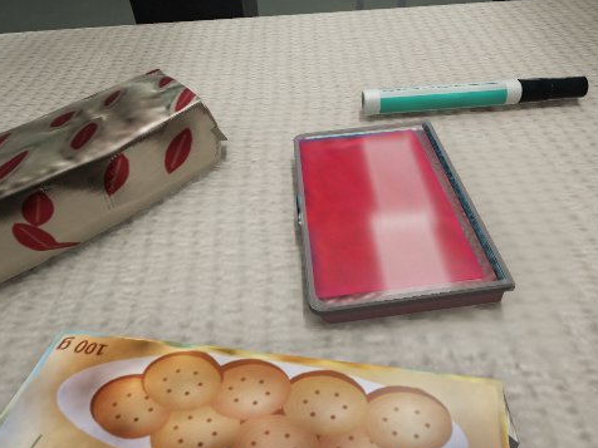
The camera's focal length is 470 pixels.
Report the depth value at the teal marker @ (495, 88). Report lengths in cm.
About 29.5 centimetres.
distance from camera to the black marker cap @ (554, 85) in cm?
About 29.5 centimetres.
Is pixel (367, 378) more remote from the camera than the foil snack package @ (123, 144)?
No.
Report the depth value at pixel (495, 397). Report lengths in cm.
About 13.9 centimetres.
